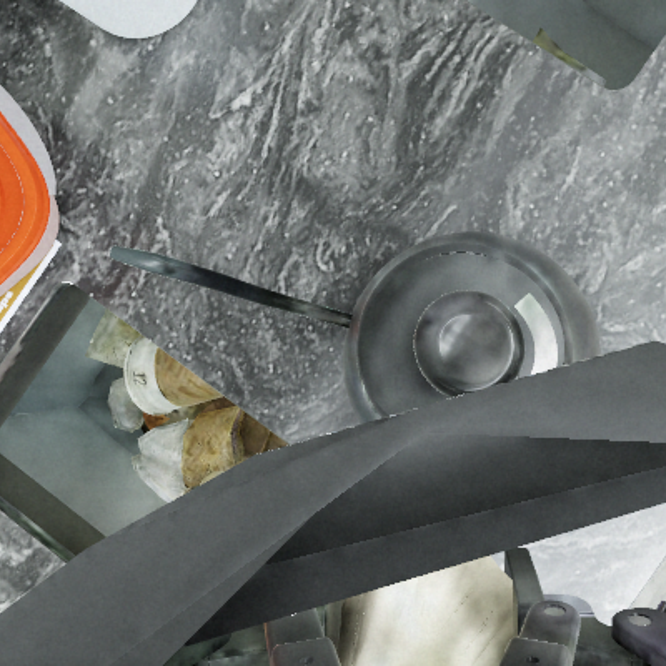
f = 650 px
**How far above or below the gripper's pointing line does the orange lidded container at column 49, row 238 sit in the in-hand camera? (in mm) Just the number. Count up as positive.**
123

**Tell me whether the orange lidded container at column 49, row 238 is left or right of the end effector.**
left

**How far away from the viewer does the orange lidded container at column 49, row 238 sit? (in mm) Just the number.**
409

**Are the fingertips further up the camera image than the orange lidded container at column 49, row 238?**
no

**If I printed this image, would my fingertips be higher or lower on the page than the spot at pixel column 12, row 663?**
higher

